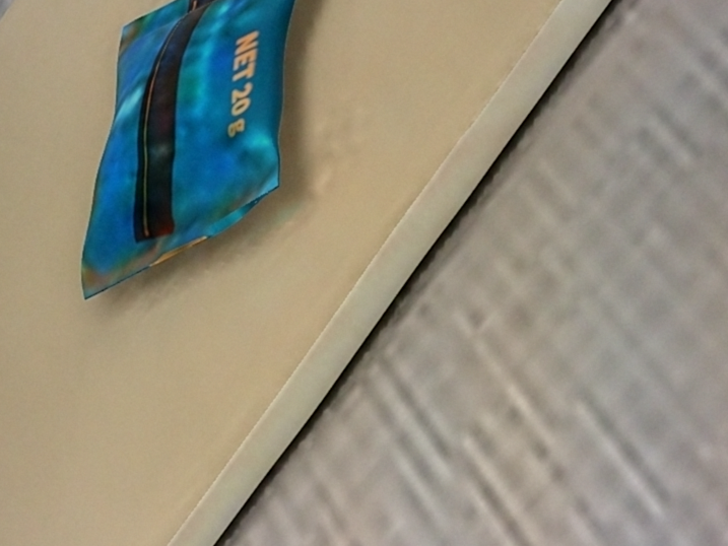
From the lens, point 689,335 is about sixty-two centimetres away.
The blue snack packet at 219,84 lies at roughly seventy-two centimetres from the camera.
The depth of point 90,537 is seventy centimetres.
The camera sees point 500,371 at a depth of sixty-five centimetres.
The camera is separated from point 343,111 by seventy-one centimetres.
